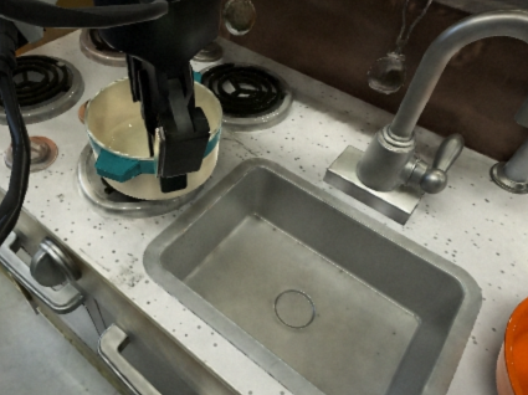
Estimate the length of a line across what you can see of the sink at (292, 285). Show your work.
Physical size ≈ 25.5 cm
Opposite edges: (175, 220), (453, 376)
Size in pixels = √((453 − 175)² + (376 − 220)²) = 319 px
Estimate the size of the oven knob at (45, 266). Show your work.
Physical size ≈ 4.1 cm
Opposite edges: (34, 255), (61, 283)
Size in pixels = √((61 − 34)² + (283 − 255)²) = 39 px
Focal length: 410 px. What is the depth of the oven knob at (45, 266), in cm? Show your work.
Depth = focal length × physical size ÷ size in pixels = 410 × 4.1 ÷ 39 = 43.1 cm
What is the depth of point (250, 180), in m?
0.447
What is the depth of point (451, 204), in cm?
42.2
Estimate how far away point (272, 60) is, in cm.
58.7
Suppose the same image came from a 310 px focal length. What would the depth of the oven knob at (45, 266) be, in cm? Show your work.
Depth = focal length × physical size ÷ size in pixels = 310 × 4.1 ÷ 39 = 32.6 cm
